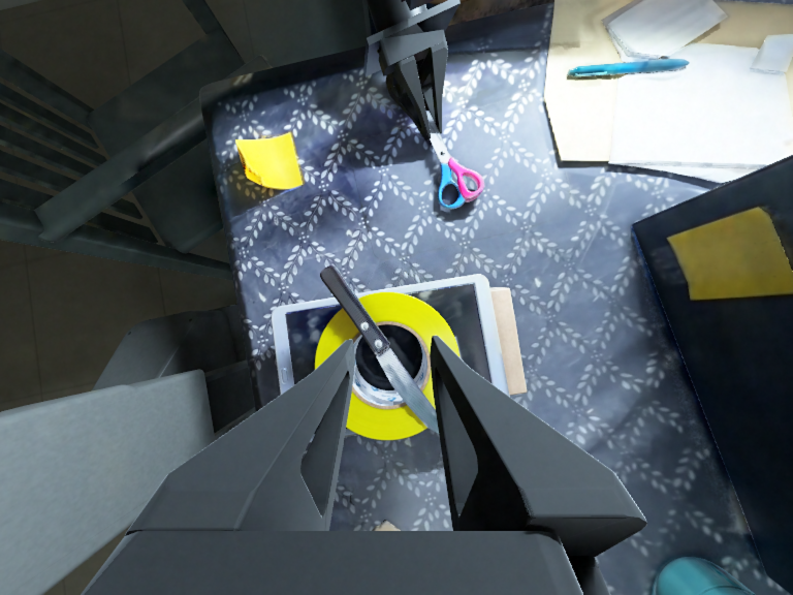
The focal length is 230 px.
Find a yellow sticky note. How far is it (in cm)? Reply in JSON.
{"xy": [270, 154], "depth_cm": 31.5}
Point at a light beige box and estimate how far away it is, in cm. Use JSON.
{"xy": [507, 335], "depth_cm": 27.0}
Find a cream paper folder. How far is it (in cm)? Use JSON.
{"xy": [580, 139], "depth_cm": 30.3}
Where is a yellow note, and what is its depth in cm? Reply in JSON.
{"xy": [764, 264], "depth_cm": 19.7}
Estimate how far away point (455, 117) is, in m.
0.315
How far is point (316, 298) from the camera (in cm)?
31.4
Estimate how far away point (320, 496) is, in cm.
8.1
